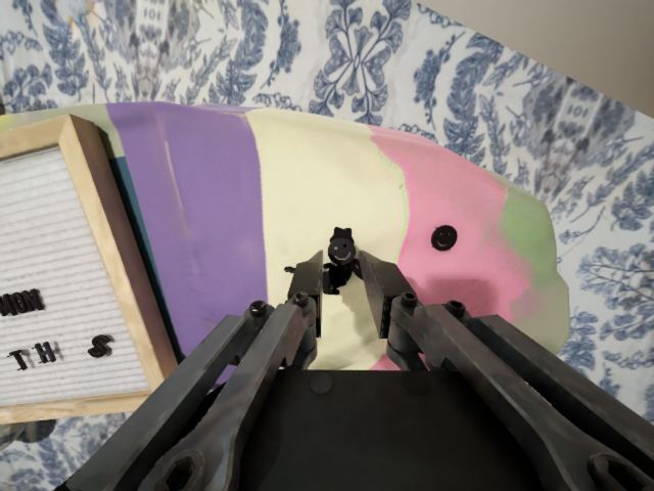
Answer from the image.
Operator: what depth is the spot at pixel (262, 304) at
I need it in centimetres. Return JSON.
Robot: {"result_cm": 6.4}
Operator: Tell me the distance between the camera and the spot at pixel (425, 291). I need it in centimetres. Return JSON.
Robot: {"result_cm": 16.1}
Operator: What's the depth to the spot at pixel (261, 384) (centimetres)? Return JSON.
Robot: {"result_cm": 3.7}
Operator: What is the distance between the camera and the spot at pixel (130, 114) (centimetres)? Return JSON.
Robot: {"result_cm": 14.7}
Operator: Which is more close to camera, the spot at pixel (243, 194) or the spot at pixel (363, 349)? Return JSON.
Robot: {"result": "spot at pixel (243, 194)"}
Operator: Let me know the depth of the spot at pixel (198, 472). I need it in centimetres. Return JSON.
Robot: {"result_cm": 2.5}
